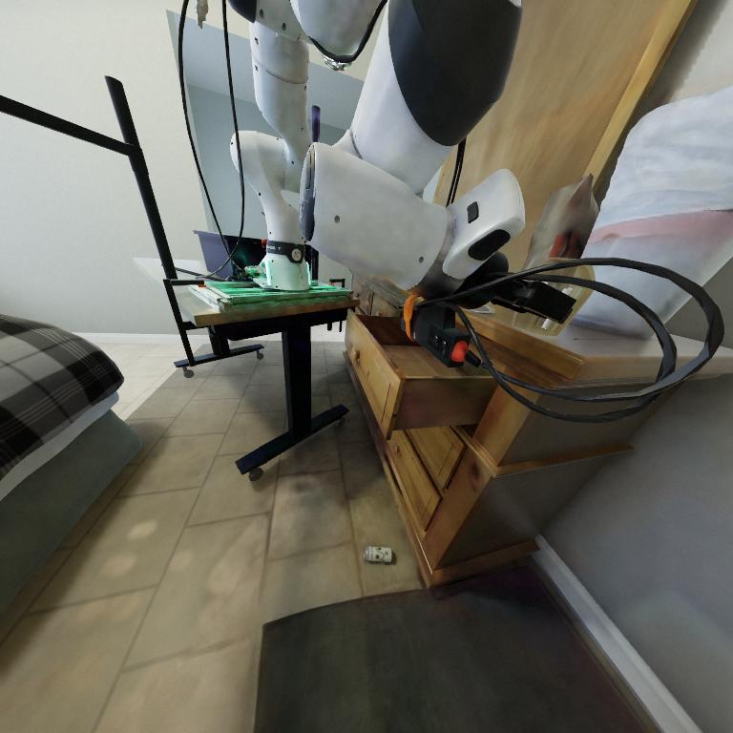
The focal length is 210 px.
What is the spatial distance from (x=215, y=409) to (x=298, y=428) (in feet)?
2.233

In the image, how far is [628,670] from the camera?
1.899 ft

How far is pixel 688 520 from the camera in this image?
49.1 centimetres

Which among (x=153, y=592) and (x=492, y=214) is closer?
(x=492, y=214)

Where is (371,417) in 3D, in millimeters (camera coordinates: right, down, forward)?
(32, 311, 1294)

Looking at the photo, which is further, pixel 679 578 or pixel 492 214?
pixel 679 578

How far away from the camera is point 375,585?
70.0 cm

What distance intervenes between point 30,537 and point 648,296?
164.9 cm

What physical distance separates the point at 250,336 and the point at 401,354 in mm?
531

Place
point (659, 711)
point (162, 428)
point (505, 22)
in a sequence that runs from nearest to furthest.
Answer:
1. point (505, 22)
2. point (659, 711)
3. point (162, 428)

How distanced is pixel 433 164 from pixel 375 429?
1.152m

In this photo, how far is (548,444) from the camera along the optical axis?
458 mm

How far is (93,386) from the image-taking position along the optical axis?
0.769 meters

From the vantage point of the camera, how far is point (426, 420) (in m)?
0.475

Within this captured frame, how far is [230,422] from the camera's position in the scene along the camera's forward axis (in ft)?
4.065

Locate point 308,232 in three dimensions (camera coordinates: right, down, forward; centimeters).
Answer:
(-5.2, -12.1, 19.1)

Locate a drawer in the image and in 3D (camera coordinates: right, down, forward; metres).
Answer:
(425, 507), at (0.193, 0.462, 0.699)

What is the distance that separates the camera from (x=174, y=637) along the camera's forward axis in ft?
1.856
